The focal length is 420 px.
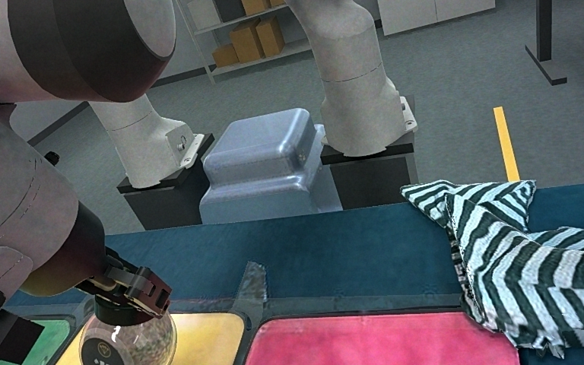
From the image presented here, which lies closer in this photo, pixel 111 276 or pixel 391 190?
pixel 111 276

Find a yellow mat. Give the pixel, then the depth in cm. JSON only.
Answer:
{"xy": [200, 338], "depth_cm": 53.6}

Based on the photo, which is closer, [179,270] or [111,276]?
[111,276]

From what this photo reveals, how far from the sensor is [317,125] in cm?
106.6

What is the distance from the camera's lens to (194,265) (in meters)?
0.671

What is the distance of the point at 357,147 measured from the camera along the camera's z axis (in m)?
0.759

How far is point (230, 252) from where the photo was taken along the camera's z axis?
67.0cm

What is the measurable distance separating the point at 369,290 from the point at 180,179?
55.5 centimetres

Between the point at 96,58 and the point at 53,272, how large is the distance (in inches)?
6.39

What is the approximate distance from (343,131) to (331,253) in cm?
25.7

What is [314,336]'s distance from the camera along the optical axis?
0.483 m

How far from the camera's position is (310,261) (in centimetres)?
59.5

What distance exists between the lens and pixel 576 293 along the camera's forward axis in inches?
15.36

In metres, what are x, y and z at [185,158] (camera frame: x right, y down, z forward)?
(-0.249, -0.056, 0.983)

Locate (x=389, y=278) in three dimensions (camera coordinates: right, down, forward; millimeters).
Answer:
(121, 120, 524)

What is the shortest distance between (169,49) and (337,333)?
1.177ft

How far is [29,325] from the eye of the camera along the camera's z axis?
0.267m

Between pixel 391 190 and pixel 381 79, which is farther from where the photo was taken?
pixel 391 190
